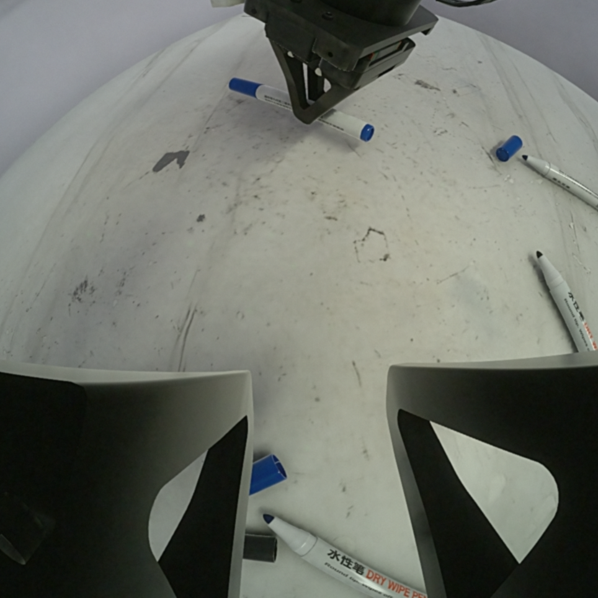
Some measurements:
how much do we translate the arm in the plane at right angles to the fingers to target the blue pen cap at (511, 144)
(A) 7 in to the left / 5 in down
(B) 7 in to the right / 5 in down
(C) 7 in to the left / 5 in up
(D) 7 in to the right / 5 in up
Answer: (D) 7 in to the right / 5 in up
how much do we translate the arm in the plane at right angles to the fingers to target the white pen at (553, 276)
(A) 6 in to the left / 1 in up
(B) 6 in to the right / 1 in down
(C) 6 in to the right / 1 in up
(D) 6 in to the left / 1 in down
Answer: (C) 6 in to the right / 1 in up
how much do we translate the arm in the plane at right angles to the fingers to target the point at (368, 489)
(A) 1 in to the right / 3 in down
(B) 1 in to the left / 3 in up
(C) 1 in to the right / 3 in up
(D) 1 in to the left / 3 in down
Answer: (A) 1 in to the right / 3 in down
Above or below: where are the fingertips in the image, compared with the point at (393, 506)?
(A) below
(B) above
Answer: (B) above
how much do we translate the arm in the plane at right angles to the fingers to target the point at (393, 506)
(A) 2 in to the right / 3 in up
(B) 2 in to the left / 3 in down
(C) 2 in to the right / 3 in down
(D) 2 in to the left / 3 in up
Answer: (C) 2 in to the right / 3 in down
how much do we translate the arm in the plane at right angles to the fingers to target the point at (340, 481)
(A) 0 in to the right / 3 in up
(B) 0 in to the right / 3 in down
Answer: (B) 0 in to the right / 3 in down
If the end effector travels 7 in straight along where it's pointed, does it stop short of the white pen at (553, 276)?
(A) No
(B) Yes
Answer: (A) No
